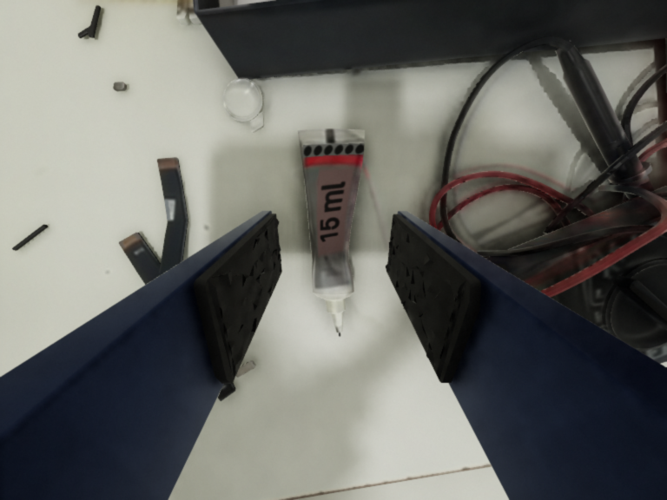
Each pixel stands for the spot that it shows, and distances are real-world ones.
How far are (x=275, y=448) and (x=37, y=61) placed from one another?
0.239 metres

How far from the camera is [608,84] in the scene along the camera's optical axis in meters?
0.113

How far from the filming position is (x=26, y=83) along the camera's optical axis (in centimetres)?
11.1

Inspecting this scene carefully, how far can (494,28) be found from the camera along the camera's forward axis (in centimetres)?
8.9

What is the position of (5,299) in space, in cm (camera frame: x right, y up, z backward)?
(-17.5, -2.7, -11.6)

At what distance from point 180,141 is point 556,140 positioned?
0.197 meters

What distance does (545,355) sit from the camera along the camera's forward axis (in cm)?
2.6

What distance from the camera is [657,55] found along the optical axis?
11.3 cm

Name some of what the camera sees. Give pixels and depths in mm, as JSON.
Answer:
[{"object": "grey glue tube", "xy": [325, 183], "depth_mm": 105}, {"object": "small clear disc", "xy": [251, 103], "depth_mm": 110}]

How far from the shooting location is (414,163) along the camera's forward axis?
114 mm

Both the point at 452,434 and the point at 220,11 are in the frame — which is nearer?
the point at 220,11

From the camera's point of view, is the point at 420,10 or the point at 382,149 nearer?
the point at 420,10

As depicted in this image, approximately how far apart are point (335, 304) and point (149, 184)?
115 millimetres

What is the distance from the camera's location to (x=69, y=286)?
0.116 metres

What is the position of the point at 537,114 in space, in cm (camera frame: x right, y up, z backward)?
(10.7, 7.1, -11.4)

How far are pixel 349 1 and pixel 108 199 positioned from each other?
143 millimetres

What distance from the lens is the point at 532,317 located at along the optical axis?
0.090ft
